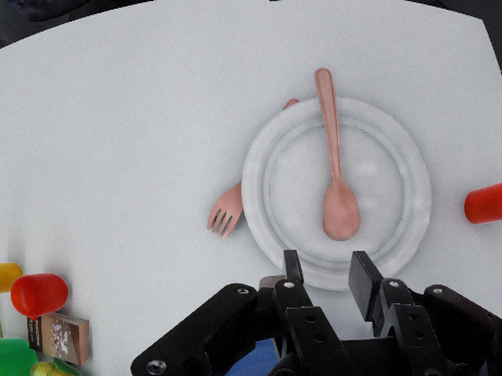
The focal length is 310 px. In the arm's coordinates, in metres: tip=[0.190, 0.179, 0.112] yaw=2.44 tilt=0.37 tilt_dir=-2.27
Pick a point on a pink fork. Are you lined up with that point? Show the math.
Pink fork: pixel (227, 201)
Spot straight below the gripper: (301, 253)
Gap right in the image: about -0.067 m
Gap up in the image: about 0.043 m
Image right, in the arm's axes = (cos(yaw), sin(yaw)) = (cos(2.44), sin(2.44)) = (-0.764, 0.645)
Image up, in the arm's axes = (-sin(yaw), cos(yaw)) = (-0.645, -0.764)
Move = gap right * image right + gap up * image up = -0.067 * (-0.764, 0.645) + 0.043 * (-0.645, -0.764) = (0.023, -0.076) m
New position = tip + move = (0.190, 0.179) + (0.023, -0.076) = (0.213, 0.103) m
Distance to move = sqrt(0.023^2 + (-0.076)^2) = 0.079 m
Lined up (within 0.02 m)? 0.079 >= 0.02, so no
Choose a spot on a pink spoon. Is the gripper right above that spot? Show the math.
Pink spoon: pixel (343, 229)
Spot straight below the gripper: (301, 253)
Gap right in the image: about 0.037 m
Gap up in the image: about 0.022 m
Image right, in the arm's axes = (cos(yaw), sin(yaw)) = (cos(2.44), sin(2.44)) = (-0.764, 0.645)
Image up, in the arm's axes = (-sin(yaw), cos(yaw)) = (-0.645, -0.764)
Move = gap right * image right + gap up * image up = 0.037 * (-0.764, 0.645) + 0.022 * (-0.645, -0.764) = (-0.042, 0.007) m
New position = tip + move = (0.190, 0.179) + (-0.042, 0.007) = (0.148, 0.186) m
Distance to move = sqrt((-0.042)^2 + 0.007^2) = 0.043 m
Lined up (within 0.02 m)? 0.043 >= 0.02, so no
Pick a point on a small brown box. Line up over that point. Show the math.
Small brown box: pixel (74, 349)
Spot straight below the gripper: (301, 253)
Gap right in the image: about -0.223 m
Gap up in the image: about -0.110 m
Image right, in the arm's axes = (cos(yaw), sin(yaw)) = (cos(2.44), sin(2.44)) = (-0.764, 0.645)
Image up, in the arm's axes = (-sin(yaw), cos(yaw)) = (-0.645, -0.764)
Move = gap right * image right + gap up * image up = -0.223 * (-0.764, 0.645) + (-0.110) * (-0.645, -0.764) = (0.241, -0.060) m
New position = tip + move = (0.190, 0.179) + (0.241, -0.060) = (0.431, 0.119) m
Distance to move = sqrt(0.241^2 + (-0.060)^2) = 0.248 m
Lined up to begin with (within 0.02 m)? 0.248 >= 0.02, so no
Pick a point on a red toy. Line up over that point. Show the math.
Red toy: pixel (34, 302)
Spot straight below the gripper: (301, 253)
Gap right in the image: about -0.242 m
Gap up in the image: about -0.056 m
Image right, in the arm's axes = (cos(yaw), sin(yaw)) = (cos(2.44), sin(2.44)) = (-0.764, 0.645)
Image up, in the arm's axes = (-sin(yaw), cos(yaw)) = (-0.645, -0.764)
Move = gap right * image right + gap up * image up = -0.242 * (-0.764, 0.645) + (-0.056) * (-0.645, -0.764) = (0.221, -0.113) m
New position = tip + move = (0.190, 0.179) + (0.221, -0.113) = (0.411, 0.066) m
Distance to move = sqrt(0.221^2 + (-0.113)^2) = 0.248 m
Lined up to begin with (within 0.02 m)? 0.248 >= 0.02, so no
